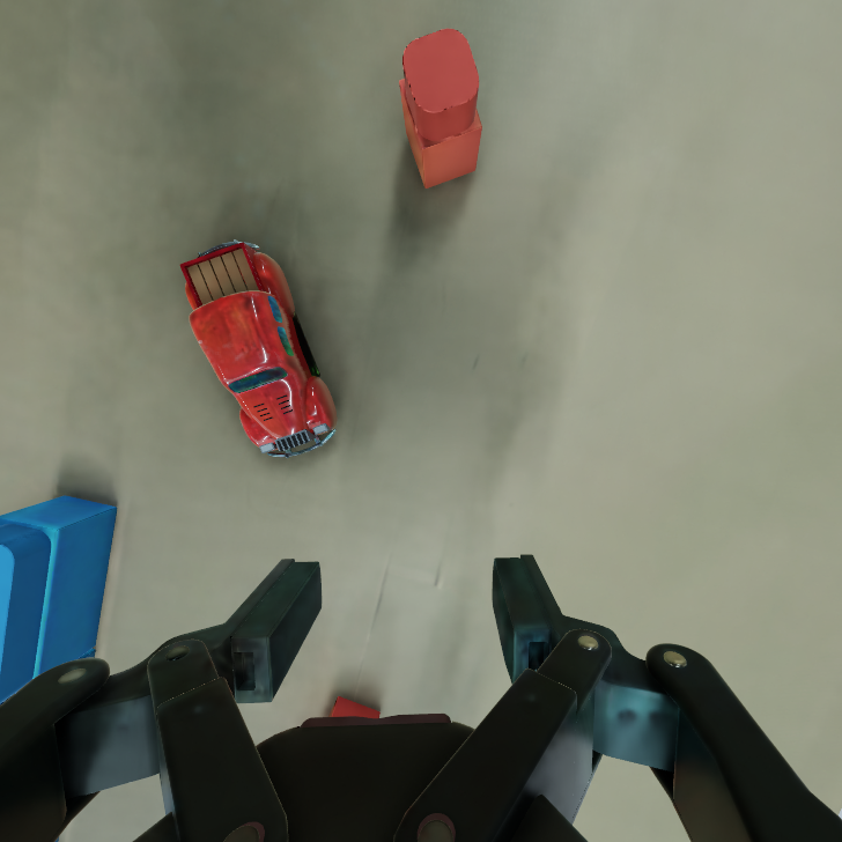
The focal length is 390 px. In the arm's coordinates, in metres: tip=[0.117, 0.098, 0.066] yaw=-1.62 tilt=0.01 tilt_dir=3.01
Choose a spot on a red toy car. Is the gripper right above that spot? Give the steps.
Red toy car: pixel (237, 341)
Where the gripper would land: (421, 505)
Gap right in the picture ≈ -0.086 m
Gap up in the picture ≈ 0.098 m
Picture right, in the arm's axes = (cos(yaw), sin(yaw)) = (cos(-1.62), sin(-1.62)) = (-0.049, -0.999)
Picture up, in the arm's axes = (-sin(yaw), cos(yaw)) = (0.999, -0.049)
Move = gap right × picture right + gap up × picture up = -0.086 × (-0.049, -0.999) + 0.098 × (0.999, -0.049) = (0.102, 0.081) m
New position = tip + move = (0.117, 0.098) + (0.102, 0.081) = (0.219, 0.179) m
Distance to move = √(0.102² + 0.081²) = 0.130 m
Lined up (within 0.02 m)? 0.130 ≥ 0.02, so no
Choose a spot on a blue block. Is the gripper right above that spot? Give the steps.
Blue block: pixel (30, 582)
Where the gripper would land: (421, 505)
Gap right in the picture ≈ -0.195 m
Gap up in the picture ≈ -0.023 m
Picture right, in the arm's axes = (cos(yaw), sin(yaw)) = (cos(-1.62), sin(-1.62)) = (-0.049, -0.999)
Picture up, in the arm's axes = (-sin(yaw), cos(yaw)) = (0.999, -0.049)
Move = gap right × picture right + gap up × picture up = -0.195 × (-0.049, -0.999) + (-0.023) × (0.999, -0.049) = (-0.013, 0.196) m
New position = tip + move = (0.117, 0.098) + (-0.013, 0.196) = (0.104, 0.294) m
Distance to move = √((-0.013)² + 0.196²) = 0.196 m
Lined up (within 0.02 m)? 0.196 ≥ 0.02, so no
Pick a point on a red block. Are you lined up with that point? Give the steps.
Red block: pixel (436, 116)
Where the gripper would land: (421, 505)
Gap right in the picture ≈ 0.012 m
Gap up in the picture ≈ 0.193 m
Picture right, in the arm's axes = (cos(yaw), sin(yaw)) = (cos(-1.62), sin(-1.62)) = (-0.049, -0.999)
Picture up, in the arm's axes = (-sin(yaw), cos(yaw)) = (0.999, -0.049)
Move = gap right × picture right + gap up × picture up = 0.012 × (-0.049, -0.999) + 0.193 × (0.999, -0.049) = (0.192, -0.021) m
New position = tip + move = (0.117, 0.098) + (0.192, -0.021) = (0.309, 0.077) m
Distance to move = √(0.192² + (-0.021)²) = 0.193 m
Lined up (within 0.02 m)? 0.193 ≥ 0.02, so no
